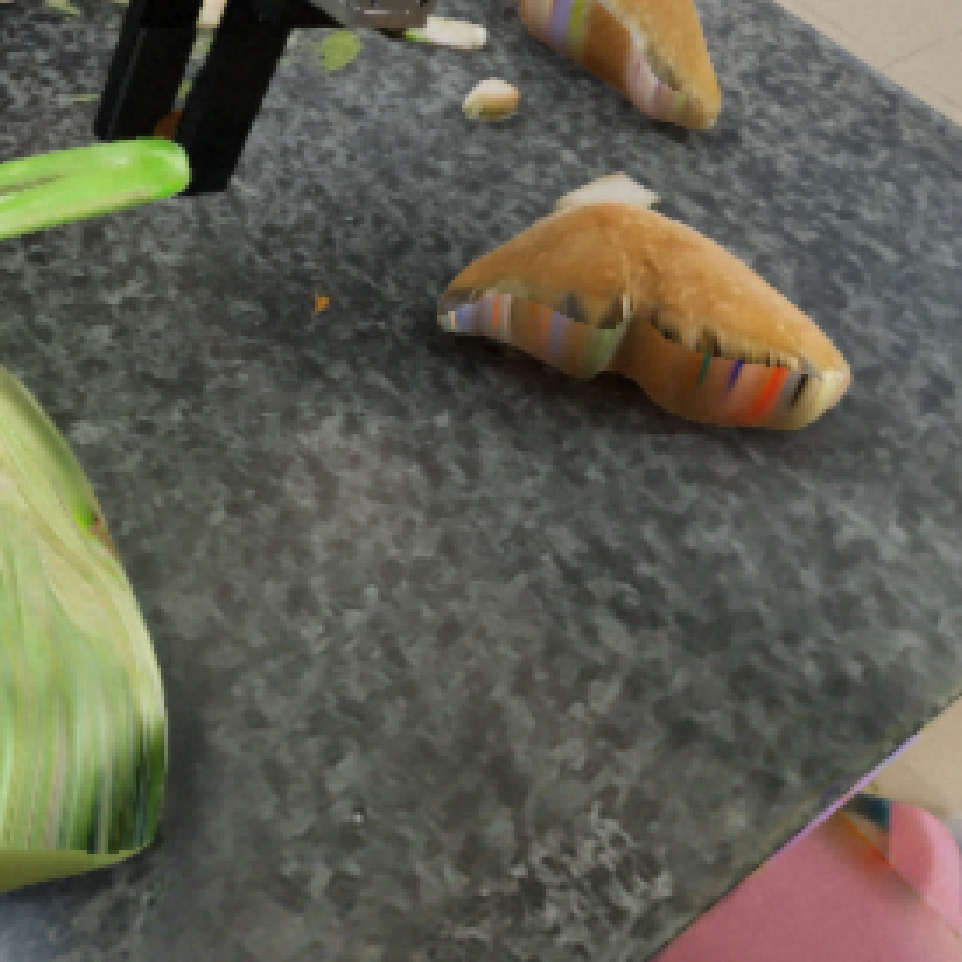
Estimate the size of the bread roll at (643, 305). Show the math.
Real size ≈ 14.2 cm
Endpoints: (493, 251), (849, 380)
Size in pixels = √((849 - 493)² + (380 - 251)²) = 379 px
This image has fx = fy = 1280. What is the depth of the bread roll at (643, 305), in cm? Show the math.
Depth = focal length · real size / size in pixels = 1280 · 14.2 / 379 = 48.0 cm
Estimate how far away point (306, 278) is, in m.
0.532
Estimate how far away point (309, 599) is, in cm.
42.8
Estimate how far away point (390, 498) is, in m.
0.460
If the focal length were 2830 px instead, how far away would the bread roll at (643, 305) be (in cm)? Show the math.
Depth = focal length · real size / size in pixels = 2830 · 14.2 / 379 = 106.0 cm
